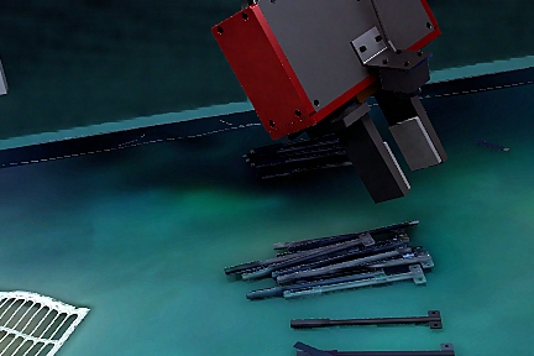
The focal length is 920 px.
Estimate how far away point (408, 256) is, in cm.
62.2
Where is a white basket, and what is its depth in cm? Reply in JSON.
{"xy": [19, 294], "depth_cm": 64.5}
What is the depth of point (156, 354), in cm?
58.2
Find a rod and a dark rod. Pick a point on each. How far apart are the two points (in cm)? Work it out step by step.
Rod: pixel (413, 275), depth: about 61.0 cm
Dark rod: pixel (314, 323), depth: about 58.1 cm
Offset across the image: about 7.4 cm
Depth offset = 61.0 - 58.1 = 2.9 cm
Total distance = sqrt(offset across the image^2 + depth offset^2) = sqrt(7.4^2 + 2.9^2) = 7.9 cm
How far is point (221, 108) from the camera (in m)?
2.528
